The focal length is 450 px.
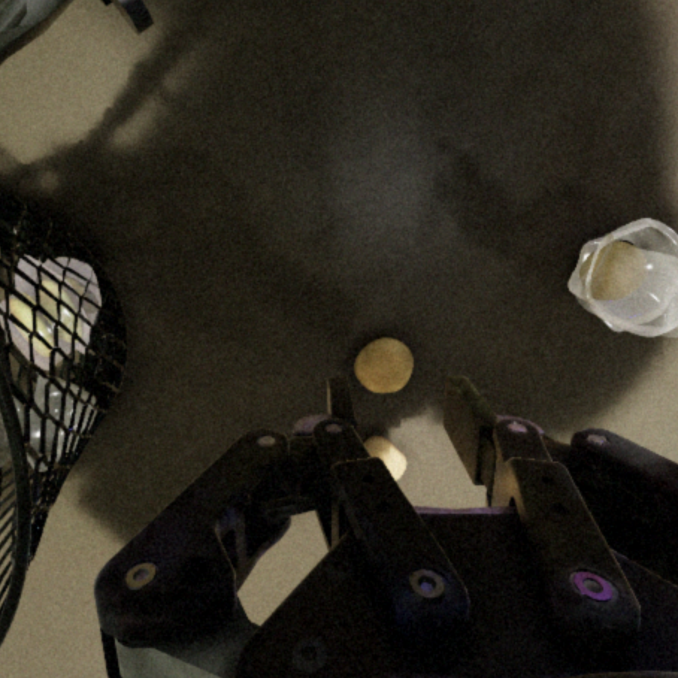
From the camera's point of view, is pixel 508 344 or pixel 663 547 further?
pixel 508 344

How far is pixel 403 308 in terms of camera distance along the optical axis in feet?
0.628

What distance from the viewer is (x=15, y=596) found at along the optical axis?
0.309 feet

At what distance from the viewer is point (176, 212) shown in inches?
6.79

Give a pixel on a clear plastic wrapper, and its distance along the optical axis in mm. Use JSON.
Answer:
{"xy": [669, 299], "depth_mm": 153}

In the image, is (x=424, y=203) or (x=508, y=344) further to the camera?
(x=508, y=344)

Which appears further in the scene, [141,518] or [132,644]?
[141,518]

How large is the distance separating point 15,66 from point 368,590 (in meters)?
0.204

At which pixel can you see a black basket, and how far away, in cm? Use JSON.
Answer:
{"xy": [21, 544], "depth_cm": 9.0}

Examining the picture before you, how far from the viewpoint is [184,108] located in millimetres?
161

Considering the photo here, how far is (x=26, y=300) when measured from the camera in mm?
109

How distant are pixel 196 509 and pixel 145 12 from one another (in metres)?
0.098

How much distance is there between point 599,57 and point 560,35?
0.017 metres

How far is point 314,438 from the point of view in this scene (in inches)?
4.86

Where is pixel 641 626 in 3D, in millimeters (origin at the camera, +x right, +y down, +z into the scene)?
(46, 44, 75)

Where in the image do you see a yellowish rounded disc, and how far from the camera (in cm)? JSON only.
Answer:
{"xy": [381, 372], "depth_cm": 19.1}

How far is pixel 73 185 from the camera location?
6.55 inches

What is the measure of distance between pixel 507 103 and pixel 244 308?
129 millimetres

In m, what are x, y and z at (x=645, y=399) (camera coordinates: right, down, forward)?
(0.135, 0.026, 0.212)

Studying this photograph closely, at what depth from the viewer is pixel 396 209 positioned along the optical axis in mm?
179
